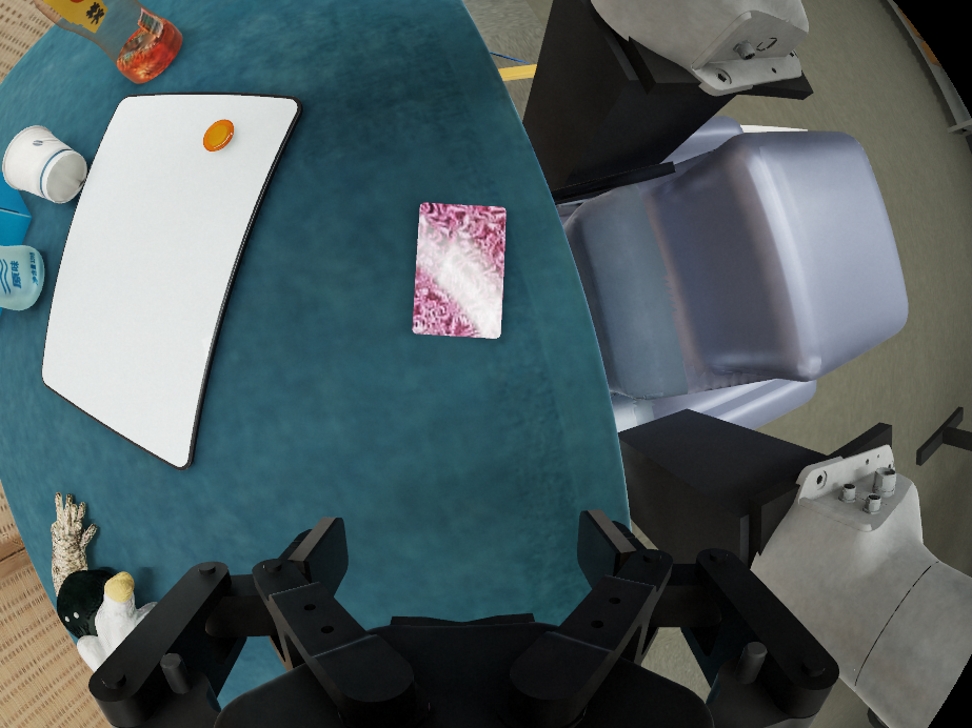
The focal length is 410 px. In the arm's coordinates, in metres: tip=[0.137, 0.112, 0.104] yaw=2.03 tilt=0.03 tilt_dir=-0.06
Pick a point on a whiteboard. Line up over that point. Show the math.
Whiteboard: pixel (150, 241)
Going straight down, the gripper lands at: (463, 451)
Offset right in the image ~ -0.242 m
Offset up in the image ~ 0.169 m
Image right, in the arm's axes = (cos(yaw), sin(yaw)) = (cos(2.03), sin(2.03)) = (-0.443, 0.896)
Image up, in the arm's axes = (-sin(yaw), cos(yaw)) = (-0.896, -0.443)
Move = offset right * image right + offset up * image up = -0.242 * (-0.443, 0.896) + 0.169 * (-0.896, -0.443) = (-0.044, -0.292) m
Goal = tip + move = (0.137, 0.112) + (-0.044, -0.292) = (0.093, -0.180) m
Distance to move = sqrt((-0.044)**2 + (-0.292)**2) = 0.295 m
Lined up before the move (within 0.02 m)? 0.295 >= 0.02, so no
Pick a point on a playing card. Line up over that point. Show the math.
Playing card: pixel (469, 233)
Going straight down, the gripper lands at: (463, 451)
Offset right in the image ~ 0.009 m
Offset up in the image ~ 0.142 m
Image right, in the arm's axes = (cos(yaw), sin(yaw)) = (cos(2.03), sin(2.03)) = (-0.443, 0.896)
Image up, in the arm's axes = (-sin(yaw), cos(yaw)) = (-0.896, -0.443)
Move = offset right * image right + offset up * image up = 0.009 * (-0.443, 0.896) + 0.142 * (-0.896, -0.443) = (-0.131, -0.055) m
Goal = tip + move = (0.137, 0.112) + (-0.131, -0.055) = (0.006, 0.057) m
Distance to move = sqrt((-0.131)**2 + (-0.055)**2) = 0.142 m
Lined up before the move (within 0.02 m)? 0.142 >= 0.02, so no
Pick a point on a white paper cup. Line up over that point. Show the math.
White paper cup: pixel (53, 179)
Going straight down, the gripper lands at: (463, 451)
Offset right in the image ~ -0.364 m
Offset up in the image ~ 0.252 m
Image right, in the arm's axes = (cos(yaw), sin(yaw)) = (cos(2.03), sin(2.03)) = (-0.443, 0.896)
Image up, in the arm's axes = (-sin(yaw), cos(yaw)) = (-0.896, -0.443)
Move = offset right * image right + offset up * image up = -0.364 * (-0.443, 0.896) + 0.252 * (-0.896, -0.443) = (-0.065, -0.438) m
Goal = tip + move = (0.137, 0.112) + (-0.065, -0.438) = (0.072, -0.326) m
Distance to move = sqrt((-0.065)**2 + (-0.438)**2) = 0.443 m
Lined up before the move (within 0.02 m)? 0.443 >= 0.02, so no
